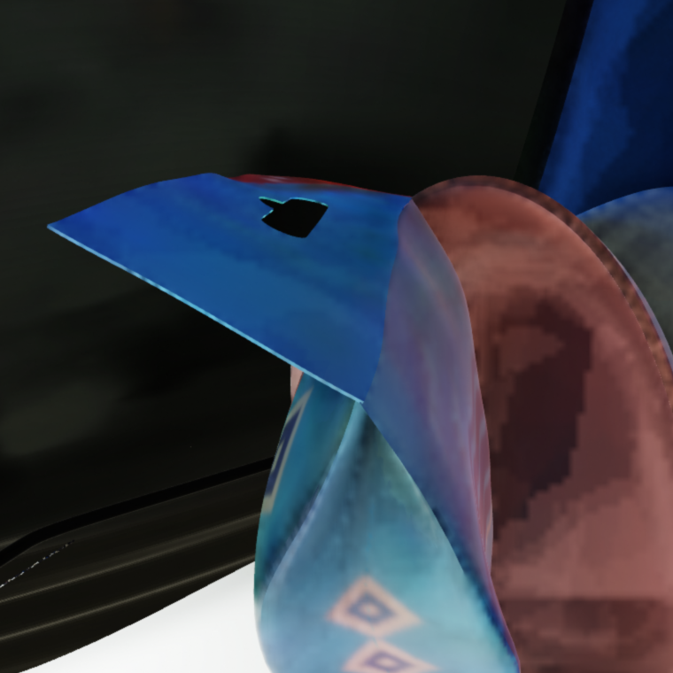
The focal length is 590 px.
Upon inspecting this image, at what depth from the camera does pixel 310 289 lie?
0.179 feet

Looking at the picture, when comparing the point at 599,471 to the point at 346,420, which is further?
the point at 599,471

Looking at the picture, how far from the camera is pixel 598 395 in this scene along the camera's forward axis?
10.7cm

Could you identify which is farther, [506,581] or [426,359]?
[506,581]

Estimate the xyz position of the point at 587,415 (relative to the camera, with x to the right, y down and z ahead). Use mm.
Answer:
(50, 15, 110)

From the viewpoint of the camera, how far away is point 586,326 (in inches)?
4.21

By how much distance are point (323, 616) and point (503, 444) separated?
8.2cm

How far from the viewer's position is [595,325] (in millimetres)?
105

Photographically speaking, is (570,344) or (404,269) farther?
(570,344)

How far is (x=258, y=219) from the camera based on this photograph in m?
0.068

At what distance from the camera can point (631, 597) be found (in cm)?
10.3

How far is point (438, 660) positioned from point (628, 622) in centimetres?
6.6

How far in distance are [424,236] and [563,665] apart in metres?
0.108

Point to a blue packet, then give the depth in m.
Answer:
(352, 624), 0.066 m

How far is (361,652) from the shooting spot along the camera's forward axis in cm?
6.9

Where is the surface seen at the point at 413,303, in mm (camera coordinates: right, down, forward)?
(9, -4, 71)

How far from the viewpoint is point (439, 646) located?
0.205 ft

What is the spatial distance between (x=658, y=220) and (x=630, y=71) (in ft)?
0.213
